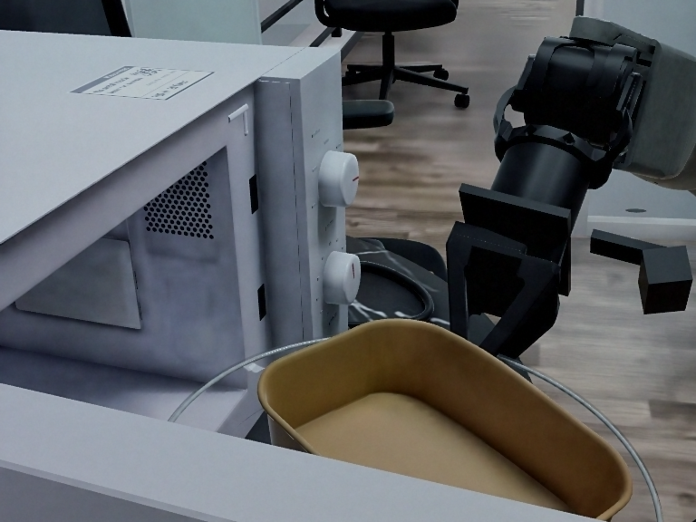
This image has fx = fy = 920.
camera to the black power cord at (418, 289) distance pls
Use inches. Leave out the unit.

33.3

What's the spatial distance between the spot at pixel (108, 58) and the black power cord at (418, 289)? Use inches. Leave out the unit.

14.0

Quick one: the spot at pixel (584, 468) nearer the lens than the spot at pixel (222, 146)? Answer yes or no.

yes

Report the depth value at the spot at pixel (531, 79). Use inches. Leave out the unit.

23.5

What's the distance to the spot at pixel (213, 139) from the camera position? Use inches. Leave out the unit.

21.1

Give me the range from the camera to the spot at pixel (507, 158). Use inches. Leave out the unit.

22.9

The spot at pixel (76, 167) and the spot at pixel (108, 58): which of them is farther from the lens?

spot at pixel (108, 58)

